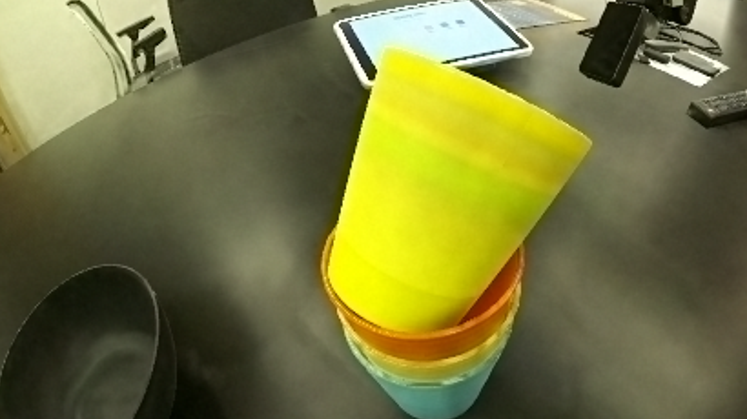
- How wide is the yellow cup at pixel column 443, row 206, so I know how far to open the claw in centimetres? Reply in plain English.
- Looks like 6.0 cm.
